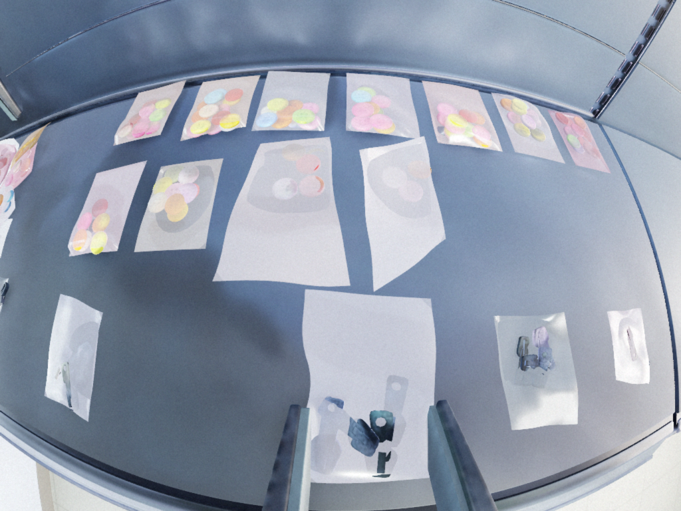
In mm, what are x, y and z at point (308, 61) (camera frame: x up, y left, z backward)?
(163, 26, -220)

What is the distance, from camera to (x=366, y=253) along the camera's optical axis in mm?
160

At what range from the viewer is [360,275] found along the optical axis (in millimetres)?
155

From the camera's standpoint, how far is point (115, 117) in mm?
207

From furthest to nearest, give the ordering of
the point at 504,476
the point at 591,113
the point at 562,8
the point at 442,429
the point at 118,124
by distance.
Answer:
the point at 591,113
the point at 118,124
the point at 562,8
the point at 504,476
the point at 442,429

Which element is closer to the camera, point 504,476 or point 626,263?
point 504,476

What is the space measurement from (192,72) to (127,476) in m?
0.31

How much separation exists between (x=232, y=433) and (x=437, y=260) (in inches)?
5.41

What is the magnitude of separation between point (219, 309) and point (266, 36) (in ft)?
0.68

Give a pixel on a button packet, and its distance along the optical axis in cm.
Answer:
[229,114], 18.6 cm

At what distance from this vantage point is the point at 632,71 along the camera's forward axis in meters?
0.16

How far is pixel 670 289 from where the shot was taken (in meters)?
0.15

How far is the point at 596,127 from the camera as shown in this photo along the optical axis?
219mm

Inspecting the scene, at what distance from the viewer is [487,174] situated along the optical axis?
183mm

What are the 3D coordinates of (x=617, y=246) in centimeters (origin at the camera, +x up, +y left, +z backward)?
(0.7, -21.2, -16.6)

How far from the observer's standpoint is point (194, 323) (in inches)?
5.63

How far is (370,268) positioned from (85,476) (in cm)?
21.6

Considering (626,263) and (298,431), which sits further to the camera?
(626,263)
